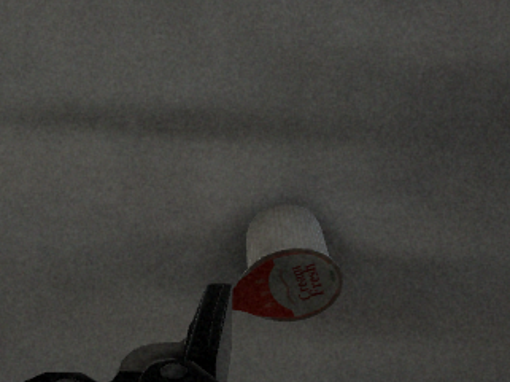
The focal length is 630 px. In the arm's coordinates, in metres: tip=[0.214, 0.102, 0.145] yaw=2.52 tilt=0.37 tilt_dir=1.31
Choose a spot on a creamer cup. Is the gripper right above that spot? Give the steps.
Creamer cup: at (305, 277)
Going straight down, the gripper lands at: (351, 165)
Gap right in the picture: about -0.018 m
Gap up in the picture: about -0.024 m
Picture right, in the arm's axes = (cos(yaw), sin(yaw)) = (cos(2.52), sin(2.52)) = (-0.813, 0.582)
Picture up, in the arm's axes = (-sin(yaw), cos(yaw)) = (-0.582, -0.813)
Move = gap right * picture right + gap up * picture up = -0.018 * (-0.813, 0.582) + (-0.024) * (-0.582, -0.813) = (0.029, 0.009) m
Goal = tip + move = (0.214, 0.102) + (0.029, 0.009) = (0.243, 0.111) m
Distance to move = sqrt(0.029^2 + 0.009^2) = 0.030 m
Lined up (within 0.02 m)? 0.030 >= 0.02, so no
